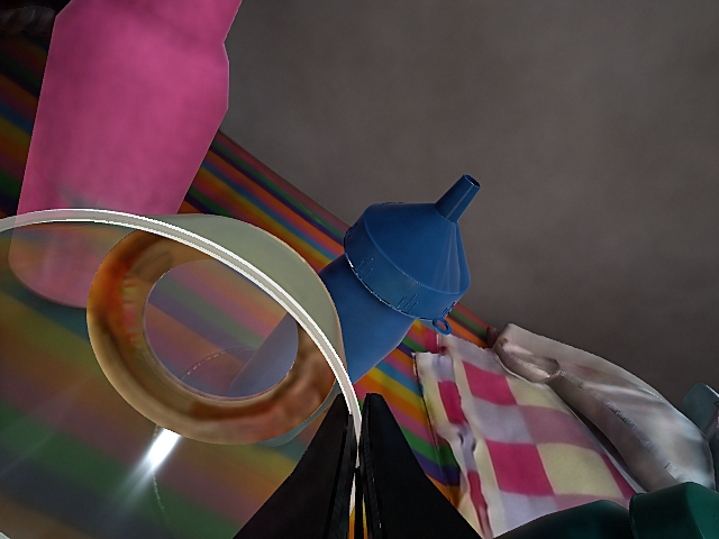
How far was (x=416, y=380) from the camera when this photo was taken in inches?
19.91

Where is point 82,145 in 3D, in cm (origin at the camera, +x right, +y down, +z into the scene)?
(-15.8, -7.1, 21.3)

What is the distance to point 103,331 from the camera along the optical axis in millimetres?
136

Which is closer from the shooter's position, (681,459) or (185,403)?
(185,403)

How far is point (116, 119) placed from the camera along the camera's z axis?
206mm

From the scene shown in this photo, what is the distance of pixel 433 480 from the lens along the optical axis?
1.306 ft

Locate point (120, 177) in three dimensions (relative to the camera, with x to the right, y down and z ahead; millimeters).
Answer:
(-146, -56, 228)

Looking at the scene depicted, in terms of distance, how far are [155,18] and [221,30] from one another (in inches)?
1.39

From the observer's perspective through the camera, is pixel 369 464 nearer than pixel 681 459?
Yes

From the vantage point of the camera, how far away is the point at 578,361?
2.028 feet

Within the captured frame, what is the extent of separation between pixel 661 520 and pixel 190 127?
295mm

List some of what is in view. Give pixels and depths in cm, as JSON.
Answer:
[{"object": "greyish-beige cloth", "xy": [676, 449], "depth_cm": 43.8}, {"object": "blue funnel", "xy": [407, 268], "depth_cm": 20.4}]

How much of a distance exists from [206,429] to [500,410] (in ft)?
1.59

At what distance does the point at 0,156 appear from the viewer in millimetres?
349

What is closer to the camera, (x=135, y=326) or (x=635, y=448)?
(x=135, y=326)

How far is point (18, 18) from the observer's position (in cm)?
46.1

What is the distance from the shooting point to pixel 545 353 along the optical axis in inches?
25.09

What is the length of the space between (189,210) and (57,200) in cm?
22.9
